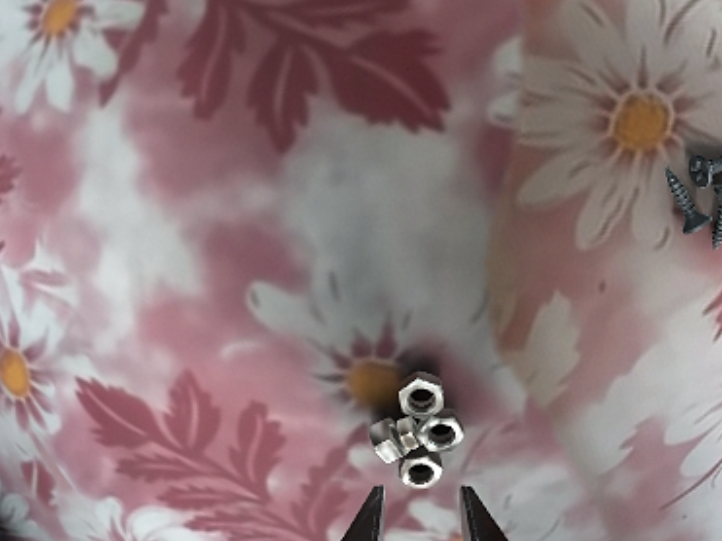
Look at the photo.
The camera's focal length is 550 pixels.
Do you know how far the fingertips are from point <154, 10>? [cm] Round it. approx. 13 centimeters
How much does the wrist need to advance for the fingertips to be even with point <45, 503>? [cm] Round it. approx. 1 centimeter
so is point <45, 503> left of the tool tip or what yes
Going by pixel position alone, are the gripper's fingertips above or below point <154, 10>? below
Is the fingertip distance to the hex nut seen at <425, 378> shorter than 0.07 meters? yes
